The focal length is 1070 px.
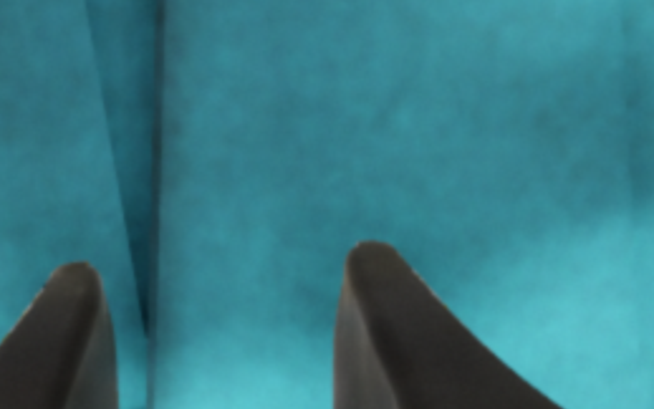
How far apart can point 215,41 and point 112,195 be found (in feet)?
0.082

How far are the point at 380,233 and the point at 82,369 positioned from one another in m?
0.055

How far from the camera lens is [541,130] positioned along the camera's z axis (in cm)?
14.0

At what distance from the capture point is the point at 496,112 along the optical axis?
5.44 inches

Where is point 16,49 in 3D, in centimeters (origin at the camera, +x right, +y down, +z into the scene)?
(-3.8, -1.9, 13.0)

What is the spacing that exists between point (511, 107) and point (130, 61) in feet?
0.160

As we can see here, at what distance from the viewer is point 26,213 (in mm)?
137

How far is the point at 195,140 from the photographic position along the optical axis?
5.26 inches

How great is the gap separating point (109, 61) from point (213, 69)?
0.014 m

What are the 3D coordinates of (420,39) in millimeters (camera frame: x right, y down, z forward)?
(11, -20, 134)

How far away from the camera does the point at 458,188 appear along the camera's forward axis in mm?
141

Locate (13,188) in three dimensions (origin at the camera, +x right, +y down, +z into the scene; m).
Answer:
(-0.041, -0.002, 0.136)

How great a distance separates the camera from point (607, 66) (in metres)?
0.138

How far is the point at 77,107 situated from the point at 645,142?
73mm

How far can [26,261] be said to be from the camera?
139mm

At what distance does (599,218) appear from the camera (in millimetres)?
145

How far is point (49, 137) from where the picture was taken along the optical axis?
0.134 m

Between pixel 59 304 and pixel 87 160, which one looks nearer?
pixel 59 304
